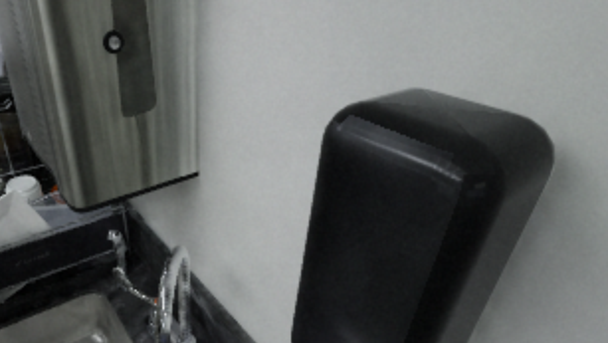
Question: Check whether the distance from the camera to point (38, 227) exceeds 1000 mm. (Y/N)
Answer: N.

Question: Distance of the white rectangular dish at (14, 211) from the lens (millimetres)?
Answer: 637 mm.

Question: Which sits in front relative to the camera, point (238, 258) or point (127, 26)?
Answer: Point (127, 26).

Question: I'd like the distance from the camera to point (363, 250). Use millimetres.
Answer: 274 mm.

